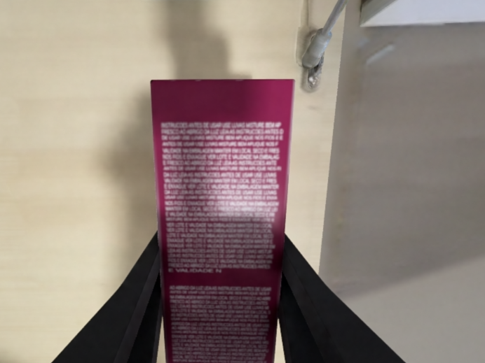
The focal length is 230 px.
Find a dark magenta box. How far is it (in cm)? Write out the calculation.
Location: (226, 222)
Opposite edges: (160, 265), (282, 265)
Span in the image = 282 − 160 = 122 px
True span ≈ 4.8 cm
Distance = focal length × true span / span in the image = 230 × 4.8 / 122 = 9.0 cm
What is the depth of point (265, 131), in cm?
8.0
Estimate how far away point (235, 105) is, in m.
0.08
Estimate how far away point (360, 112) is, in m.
0.25
